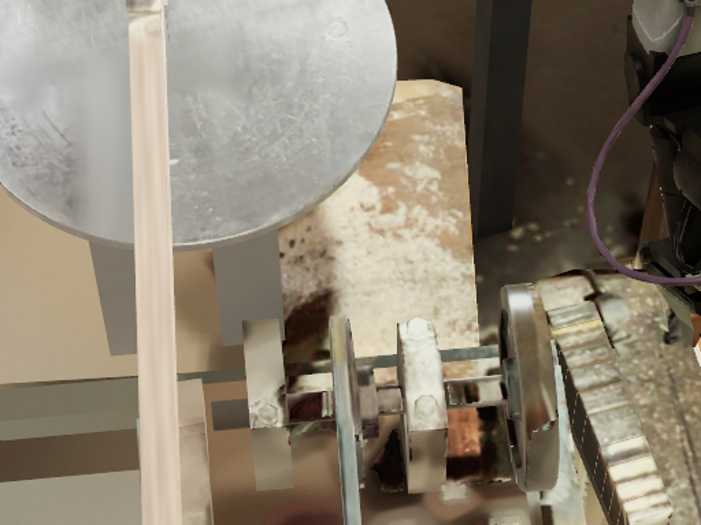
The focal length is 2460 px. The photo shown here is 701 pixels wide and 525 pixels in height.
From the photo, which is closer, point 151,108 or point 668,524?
point 151,108

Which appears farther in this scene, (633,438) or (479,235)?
(479,235)

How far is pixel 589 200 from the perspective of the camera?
1.89 metres

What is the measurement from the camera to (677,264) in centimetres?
193.3

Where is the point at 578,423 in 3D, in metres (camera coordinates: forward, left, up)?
(2.070, -0.192, -0.136)

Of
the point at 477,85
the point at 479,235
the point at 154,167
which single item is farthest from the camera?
the point at 479,235

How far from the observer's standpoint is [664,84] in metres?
1.87

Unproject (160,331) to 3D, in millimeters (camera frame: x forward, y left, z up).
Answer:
(1487, 115, -42)

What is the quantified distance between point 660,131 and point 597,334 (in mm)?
223

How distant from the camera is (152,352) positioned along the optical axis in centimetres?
148.1

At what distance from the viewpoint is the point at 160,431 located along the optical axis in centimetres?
145.9

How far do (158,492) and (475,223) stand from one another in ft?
4.42

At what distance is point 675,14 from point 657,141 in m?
0.12

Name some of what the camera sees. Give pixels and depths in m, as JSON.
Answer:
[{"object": "long segmented block", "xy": [611, 420], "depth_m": 2.029}]

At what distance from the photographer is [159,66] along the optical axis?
1.57m

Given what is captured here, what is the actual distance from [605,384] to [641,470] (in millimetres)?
81

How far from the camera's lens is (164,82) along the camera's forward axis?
5.205ft

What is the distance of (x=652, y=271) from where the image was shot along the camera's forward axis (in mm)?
1990
